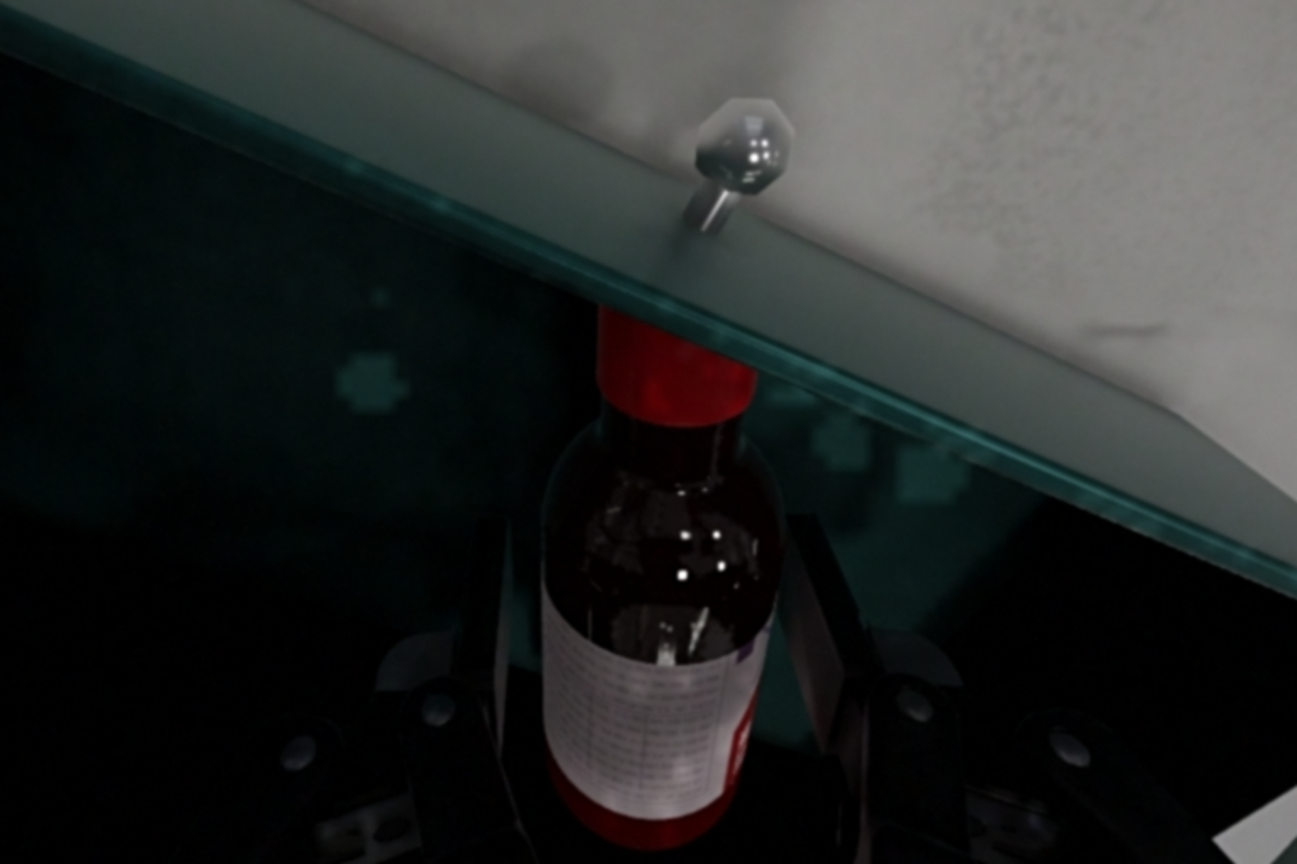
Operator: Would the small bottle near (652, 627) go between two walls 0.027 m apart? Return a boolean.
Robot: false
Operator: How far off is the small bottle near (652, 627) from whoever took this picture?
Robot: About 11.0 cm from the camera.
